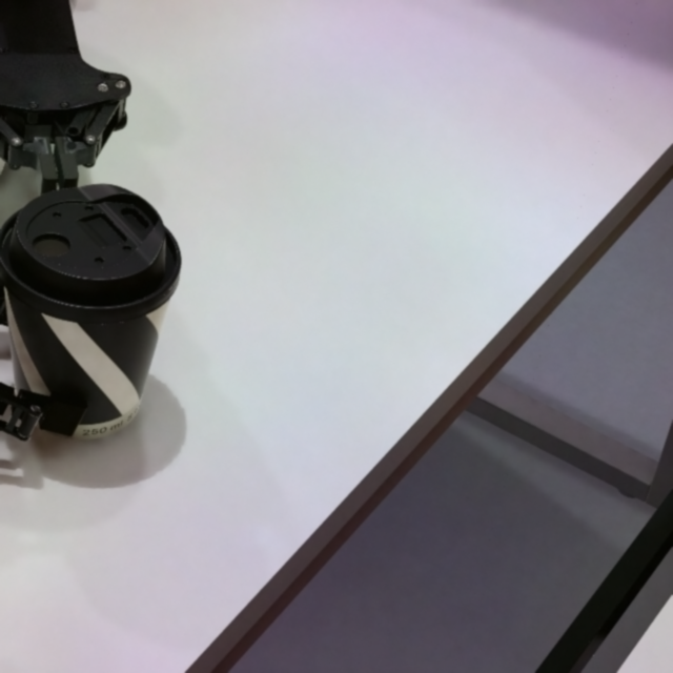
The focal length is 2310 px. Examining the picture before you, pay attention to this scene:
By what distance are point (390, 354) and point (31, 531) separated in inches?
9.19

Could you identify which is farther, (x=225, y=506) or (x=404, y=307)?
(x=404, y=307)

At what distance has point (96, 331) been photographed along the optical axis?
3.568ft

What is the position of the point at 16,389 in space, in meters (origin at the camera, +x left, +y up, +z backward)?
(0.160, -0.026, -1.150)

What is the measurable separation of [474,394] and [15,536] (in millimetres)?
323

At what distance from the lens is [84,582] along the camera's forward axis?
1077 millimetres

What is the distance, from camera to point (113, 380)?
1119mm

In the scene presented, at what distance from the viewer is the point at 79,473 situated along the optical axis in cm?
112.9

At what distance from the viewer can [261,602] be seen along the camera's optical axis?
3.603 ft

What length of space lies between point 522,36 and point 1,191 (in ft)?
1.240

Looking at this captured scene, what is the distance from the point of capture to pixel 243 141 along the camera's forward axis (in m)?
1.351

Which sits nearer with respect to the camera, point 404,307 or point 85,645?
point 85,645

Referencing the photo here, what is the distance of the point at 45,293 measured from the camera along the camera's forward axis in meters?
1.082

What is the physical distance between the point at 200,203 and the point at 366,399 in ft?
0.575

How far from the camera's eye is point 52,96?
3.927ft

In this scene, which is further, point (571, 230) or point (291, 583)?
point (571, 230)

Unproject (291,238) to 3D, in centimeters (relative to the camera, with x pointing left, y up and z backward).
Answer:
(2.5, 5.5, -129.0)

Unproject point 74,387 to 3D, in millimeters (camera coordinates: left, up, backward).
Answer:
(127, -25, -1117)

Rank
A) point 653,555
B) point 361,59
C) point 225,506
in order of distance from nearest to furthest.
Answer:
point 225,506 < point 361,59 < point 653,555

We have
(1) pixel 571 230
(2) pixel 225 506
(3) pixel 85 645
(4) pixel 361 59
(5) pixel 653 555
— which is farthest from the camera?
(5) pixel 653 555

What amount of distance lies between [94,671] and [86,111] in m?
0.313

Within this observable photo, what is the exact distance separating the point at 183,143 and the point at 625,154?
269 millimetres

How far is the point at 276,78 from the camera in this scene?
140.4 centimetres
